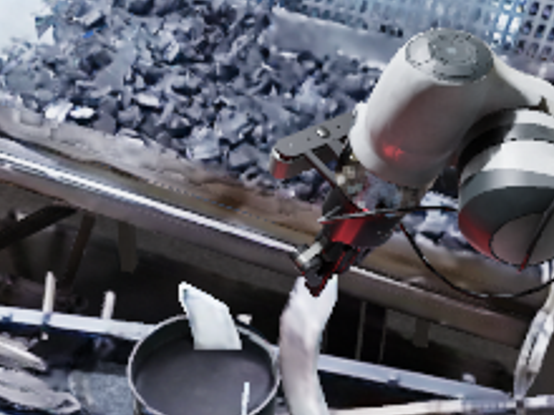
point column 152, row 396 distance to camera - 1.48m
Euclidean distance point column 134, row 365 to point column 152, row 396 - 0.05m
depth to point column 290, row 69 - 1.85m
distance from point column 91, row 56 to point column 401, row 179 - 0.81m
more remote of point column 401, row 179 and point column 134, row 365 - point column 134, row 365
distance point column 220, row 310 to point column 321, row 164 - 0.49m
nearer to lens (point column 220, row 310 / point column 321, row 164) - point column 321, row 164
